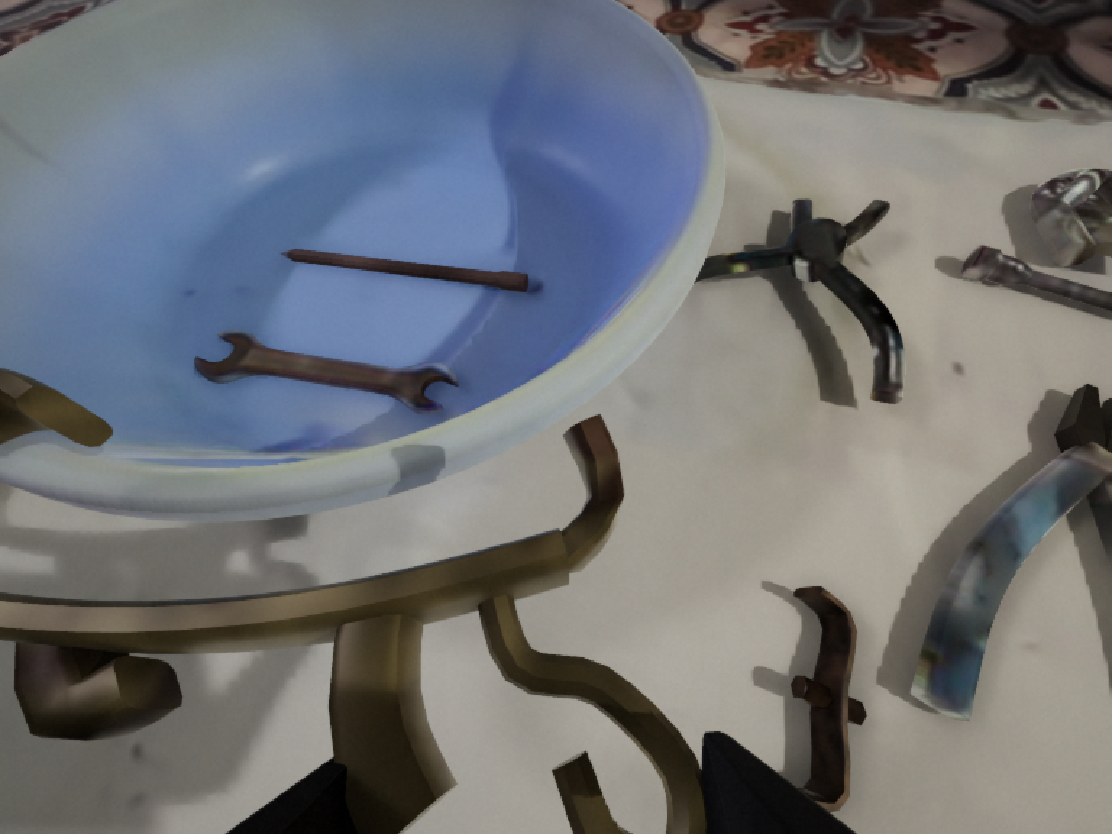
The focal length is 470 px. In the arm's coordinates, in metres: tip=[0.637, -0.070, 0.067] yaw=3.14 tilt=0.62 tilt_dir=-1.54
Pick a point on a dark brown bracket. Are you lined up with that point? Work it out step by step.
Dark brown bracket: at (834, 779)
Going straight down, the gripper lands at: (555, 721)
Error right in the image: about 0.086 m
Error up in the image: about -0.014 m
Image right, in the arm's axes = (cos(yaw), sin(yaw)) = (cos(3.14), sin(3.14)) = (-1.000, 0.002)
Image up, in the arm's axes = (-sin(yaw), cos(yaw)) = (-0.002, -1.000)
Move = error right * image right + error up * image up = 0.086 * (-1.000, 0.002) + (-0.014) * (-0.002, -1.000) = (-0.086, 0.014) m
New position = tip + move = (0.637, -0.070) + (-0.086, 0.014) = (0.551, -0.056) m
Distance to move = sqrt((-0.086)^2 + 0.014^2) = 0.087 m
Lined up (within 0.02 m)? 0.087 >= 0.02, so no
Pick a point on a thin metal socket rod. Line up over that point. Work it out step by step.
Thin metal socket rod: at (976, 265)
Going straight down, the gripper lands at: (555, 721)
Error right in the image: about 0.224 m
Error up in the image: about 0.204 m
Image right, in the arm's axes = (cos(yaw), sin(yaw)) = (cos(3.14), sin(3.14)) = (-1.000, 0.002)
Image up, in the arm's axes = (-sin(yaw), cos(yaw)) = (-0.002, -1.000)
Move = error right * image right + error up * image up = 0.224 * (-1.000, 0.002) + 0.204 * (-0.002, -1.000) = (-0.224, -0.204) m
New position = tip + move = (0.637, -0.070) + (-0.224, -0.204) = (0.413, -0.274) m
Distance to move = sqrt((-0.224)^2 + (-0.204)^2) = 0.303 m
Lined up before moving (within 0.02 m)? 0.303 >= 0.02, so no
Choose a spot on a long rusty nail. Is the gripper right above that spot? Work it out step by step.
Long rusty nail: at (424, 271)
Going straight down, the gripper lands at: (555, 721)
Error right in the image: about -0.069 m
Error up in the image: about 0.206 m
Image right, in the arm's axes = (cos(yaw), sin(yaw)) = (cos(3.14), sin(3.14)) = (-1.000, 0.002)
Image up, in the arm's axes = (-sin(yaw), cos(yaw)) = (-0.002, -1.000)
Move = error right * image right + error up * image up = -0.069 * (-1.000, 0.002) + 0.206 * (-0.002, -1.000) = (0.069, -0.206) m
New position = tip + move = (0.637, -0.070) + (0.069, -0.206) = (0.706, -0.276) m
Distance to move = sqrt(0.069^2 + (-0.206)^2) = 0.217 m
Lined up (within 0.02 m)? 0.217 >= 0.02, so no
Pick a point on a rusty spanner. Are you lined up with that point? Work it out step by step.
Rusty spanner: at (406, 377)
Going straight down, the gripper lands at: (555, 721)
Error right in the image: about -0.069 m
Error up in the image: about 0.138 m
Image right, in the arm's axes = (cos(yaw), sin(yaw)) = (cos(3.14), sin(3.14)) = (-1.000, 0.002)
Image up, in the arm's axes = (-sin(yaw), cos(yaw)) = (-0.002, -1.000)
Move = error right * image right + error up * image up = -0.069 * (-1.000, 0.002) + 0.138 * (-0.002, -1.000) = (0.069, -0.138) m
New position = tip + move = (0.637, -0.070) + (0.069, -0.138) = (0.706, -0.208) m
Distance to move = sqrt(0.069^2 + (-0.138)^2) = 0.154 m
Lined up (within 0.02 m)? 0.154 >= 0.02, so no
